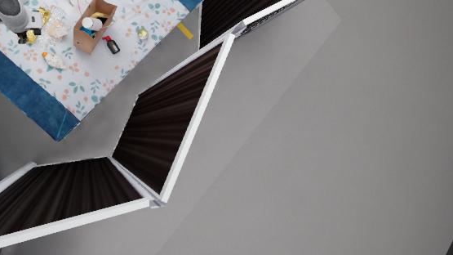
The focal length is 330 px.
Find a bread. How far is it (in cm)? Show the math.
Location: (57, 34)
Endpoints: (42, 48), (63, 22)
Span in the image = √((63 - 42)² + (48 - 22)²) = 33 px
Real span ≈ 17.6 cm
Depth = focal length × real span / span in the image = 330 × 17.6 / 33 = 176.0 cm
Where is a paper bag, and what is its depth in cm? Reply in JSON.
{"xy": [89, 45], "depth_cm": 168.0}
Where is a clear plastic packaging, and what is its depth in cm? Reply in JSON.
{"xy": [55, 11], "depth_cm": 172.3}
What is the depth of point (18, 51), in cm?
167.7
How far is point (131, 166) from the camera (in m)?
1.486
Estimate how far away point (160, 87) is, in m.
1.744
